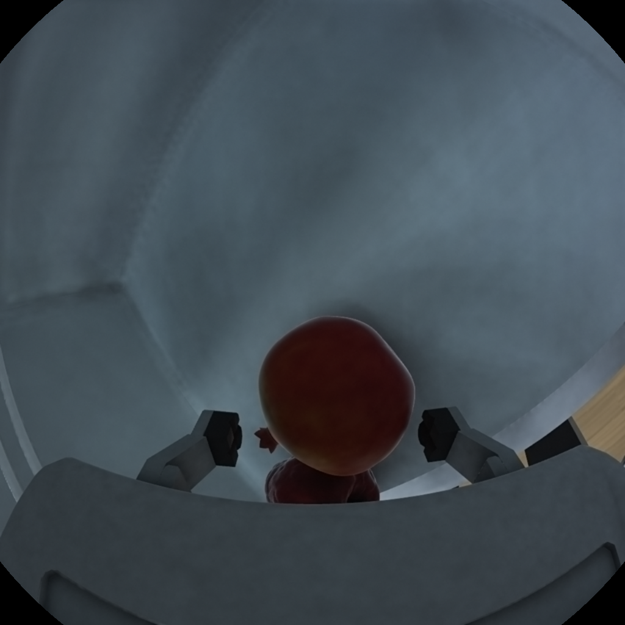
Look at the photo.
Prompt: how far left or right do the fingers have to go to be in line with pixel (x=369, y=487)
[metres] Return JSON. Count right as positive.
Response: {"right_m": 0.027}

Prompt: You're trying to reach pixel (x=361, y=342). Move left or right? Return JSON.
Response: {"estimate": "right"}

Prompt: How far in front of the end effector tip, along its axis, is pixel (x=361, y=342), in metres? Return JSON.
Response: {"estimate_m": 0.007}

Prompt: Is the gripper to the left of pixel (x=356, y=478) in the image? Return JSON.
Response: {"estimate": true}

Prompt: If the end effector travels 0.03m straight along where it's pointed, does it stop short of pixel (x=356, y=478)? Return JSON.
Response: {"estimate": false}

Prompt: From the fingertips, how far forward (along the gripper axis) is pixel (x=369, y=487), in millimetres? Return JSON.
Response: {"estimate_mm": 11}

